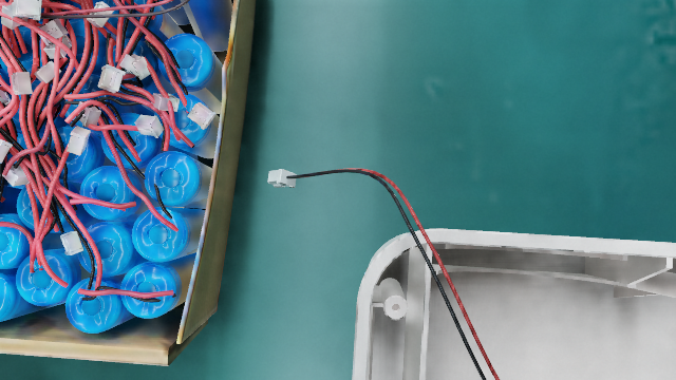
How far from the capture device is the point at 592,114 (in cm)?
25.6

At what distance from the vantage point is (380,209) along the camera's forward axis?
25.5cm

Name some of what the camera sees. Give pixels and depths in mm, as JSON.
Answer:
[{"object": "blue battery", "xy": [209, 27], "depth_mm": 229}]

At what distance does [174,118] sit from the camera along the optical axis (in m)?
0.186

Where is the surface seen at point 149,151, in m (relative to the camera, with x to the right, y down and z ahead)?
(-0.061, -0.013, 0.190)

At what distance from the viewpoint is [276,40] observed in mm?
260

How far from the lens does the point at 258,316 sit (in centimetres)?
25.4

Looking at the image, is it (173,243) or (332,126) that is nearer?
(173,243)

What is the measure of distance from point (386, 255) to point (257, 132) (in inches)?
6.63

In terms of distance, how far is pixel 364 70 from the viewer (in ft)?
0.849

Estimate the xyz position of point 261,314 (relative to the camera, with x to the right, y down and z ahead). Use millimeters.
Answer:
(-33, 54, 254)

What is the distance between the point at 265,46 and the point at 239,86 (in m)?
0.045

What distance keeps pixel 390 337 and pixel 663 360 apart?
0.062 m

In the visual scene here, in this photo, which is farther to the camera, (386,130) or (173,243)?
(386,130)

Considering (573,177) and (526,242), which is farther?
(573,177)

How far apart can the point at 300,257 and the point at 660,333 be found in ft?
0.498

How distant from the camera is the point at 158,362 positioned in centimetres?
18.5

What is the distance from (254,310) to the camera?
0.833 feet
